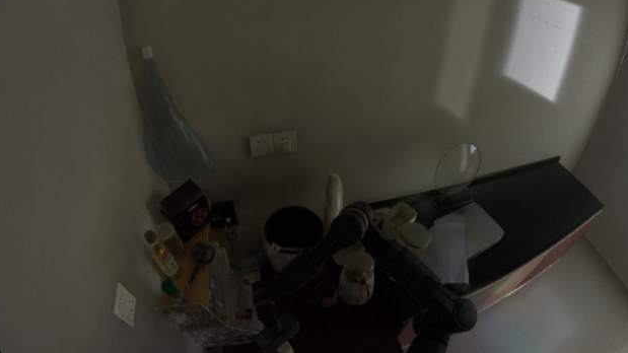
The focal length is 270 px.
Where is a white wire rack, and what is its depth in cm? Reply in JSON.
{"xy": [185, 273], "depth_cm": 70.8}
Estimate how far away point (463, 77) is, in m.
1.06
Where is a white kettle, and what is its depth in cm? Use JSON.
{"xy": [357, 289], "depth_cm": 95.5}
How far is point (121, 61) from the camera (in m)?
0.56
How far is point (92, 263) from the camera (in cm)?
36.2
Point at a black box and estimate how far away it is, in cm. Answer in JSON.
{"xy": [182, 204], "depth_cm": 75.7}
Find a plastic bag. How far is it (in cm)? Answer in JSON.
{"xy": [172, 156], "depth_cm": 77.0}
